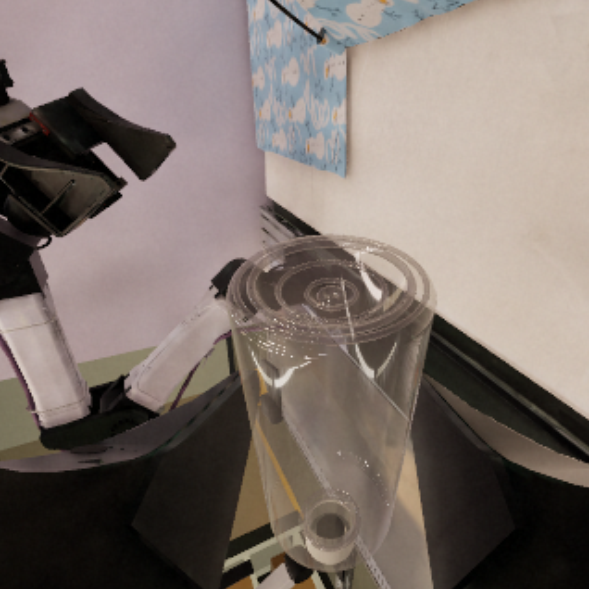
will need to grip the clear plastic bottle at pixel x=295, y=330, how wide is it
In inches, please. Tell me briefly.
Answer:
To grasp the clear plastic bottle at pixel x=295, y=330, the gripper must open about 2 inches.
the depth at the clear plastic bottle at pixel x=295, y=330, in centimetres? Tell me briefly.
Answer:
The clear plastic bottle at pixel x=295, y=330 has a depth from the camera of 9 centimetres.
